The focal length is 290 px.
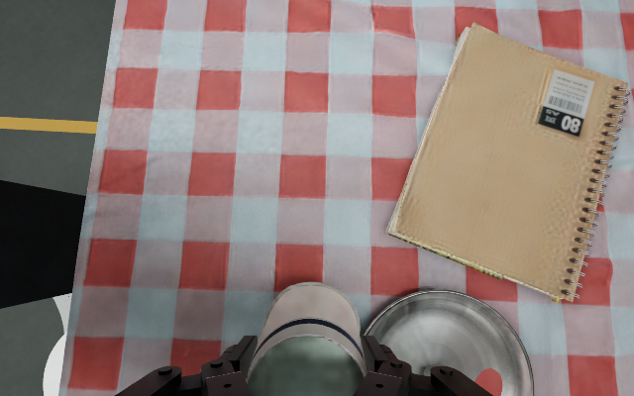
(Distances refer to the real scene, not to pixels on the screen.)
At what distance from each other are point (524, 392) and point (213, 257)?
0.883 feet

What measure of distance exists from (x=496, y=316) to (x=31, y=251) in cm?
50.5

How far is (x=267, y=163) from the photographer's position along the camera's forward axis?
0.26 m

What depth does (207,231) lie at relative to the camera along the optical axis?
24.9 cm

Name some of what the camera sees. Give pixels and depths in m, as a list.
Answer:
- brown spiral notebook (543, 167): 0.245 m

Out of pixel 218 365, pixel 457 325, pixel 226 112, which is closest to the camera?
pixel 218 365

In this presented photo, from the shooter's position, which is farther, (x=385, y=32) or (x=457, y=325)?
(x=385, y=32)

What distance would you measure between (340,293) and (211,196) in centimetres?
14.0

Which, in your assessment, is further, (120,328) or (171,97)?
(171,97)

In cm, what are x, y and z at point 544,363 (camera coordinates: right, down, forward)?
(18.4, 13.4, 23.1)

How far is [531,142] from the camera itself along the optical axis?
24.8 cm

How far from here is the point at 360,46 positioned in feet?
0.87

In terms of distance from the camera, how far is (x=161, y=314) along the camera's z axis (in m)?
0.24

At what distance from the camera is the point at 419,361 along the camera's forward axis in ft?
0.76

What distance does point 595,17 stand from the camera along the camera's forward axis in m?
0.28

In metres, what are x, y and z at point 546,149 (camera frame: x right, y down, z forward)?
(0.199, -0.042, 0.247)

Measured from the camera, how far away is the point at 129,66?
27.2 centimetres

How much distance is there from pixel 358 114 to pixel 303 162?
0.07 metres
